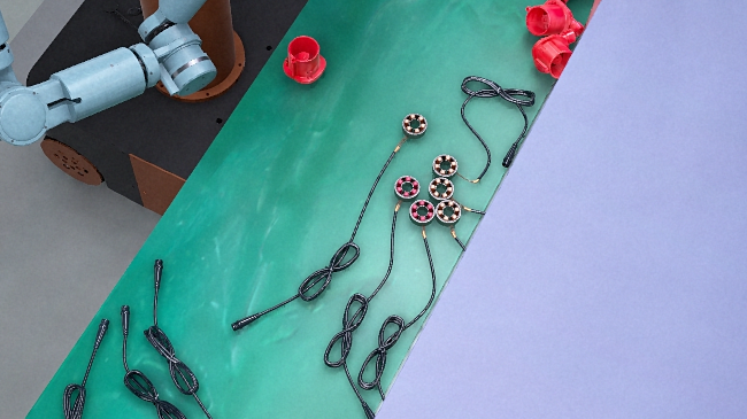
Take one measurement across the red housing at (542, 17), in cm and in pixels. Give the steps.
True size: about 6.9 cm
Endpoints: (526, 17), (573, 17)
Size in the image = 573 - 526 = 47 px
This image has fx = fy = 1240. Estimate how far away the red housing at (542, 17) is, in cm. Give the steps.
Distance from the camera = focal length * true size / size in the image = 1240 * 6.9 / 47 = 182.0 cm
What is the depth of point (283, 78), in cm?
182.2
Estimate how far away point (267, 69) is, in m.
1.83
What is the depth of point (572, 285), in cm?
112.9
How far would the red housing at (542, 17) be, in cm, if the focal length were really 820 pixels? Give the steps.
Distance from the camera = focal length * true size / size in the image = 820 * 6.9 / 47 = 120.4 cm
